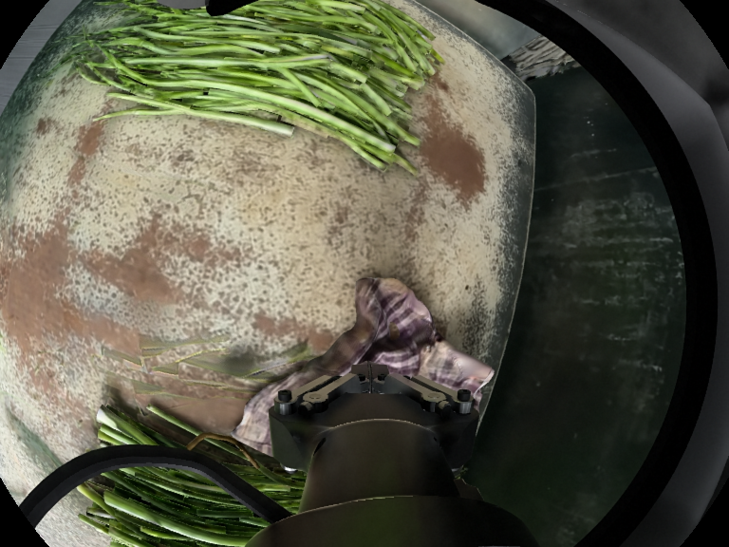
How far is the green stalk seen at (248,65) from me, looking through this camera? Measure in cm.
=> about 17.0 cm
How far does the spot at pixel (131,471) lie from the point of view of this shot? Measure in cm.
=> about 13.4 cm
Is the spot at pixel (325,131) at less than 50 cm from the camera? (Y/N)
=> Y
